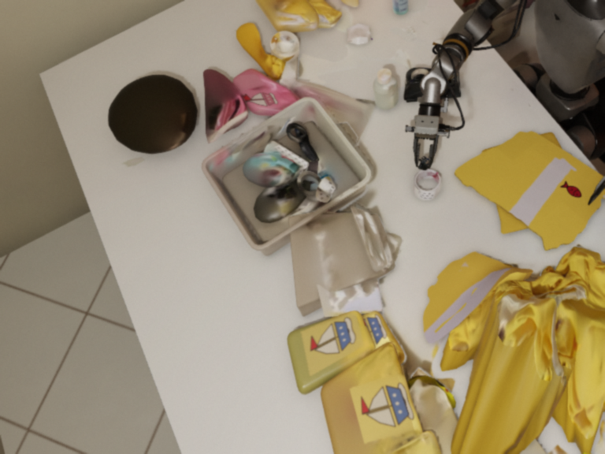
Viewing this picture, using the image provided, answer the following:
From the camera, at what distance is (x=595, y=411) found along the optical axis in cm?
128.3

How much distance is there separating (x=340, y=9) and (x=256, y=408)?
1.107 metres

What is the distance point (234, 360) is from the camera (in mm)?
1493

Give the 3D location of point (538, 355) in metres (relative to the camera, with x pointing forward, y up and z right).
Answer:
(1.252, -0.240, 0.442)

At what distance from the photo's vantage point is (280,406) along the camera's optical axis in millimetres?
1433

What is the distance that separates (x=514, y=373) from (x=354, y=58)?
933mm

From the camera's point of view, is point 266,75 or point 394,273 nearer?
point 394,273

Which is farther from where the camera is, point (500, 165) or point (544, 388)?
point (500, 165)

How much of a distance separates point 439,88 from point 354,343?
578 millimetres

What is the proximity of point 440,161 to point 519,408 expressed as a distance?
24.18 inches

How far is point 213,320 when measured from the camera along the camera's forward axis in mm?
1543

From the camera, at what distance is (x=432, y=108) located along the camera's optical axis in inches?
57.66

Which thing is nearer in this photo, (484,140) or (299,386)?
(299,386)

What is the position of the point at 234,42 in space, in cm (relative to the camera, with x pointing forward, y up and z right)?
(188.5, 52.1, -19.2)

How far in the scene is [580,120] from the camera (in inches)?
65.97

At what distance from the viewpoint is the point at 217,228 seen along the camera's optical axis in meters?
1.643

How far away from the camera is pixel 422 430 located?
133.2cm
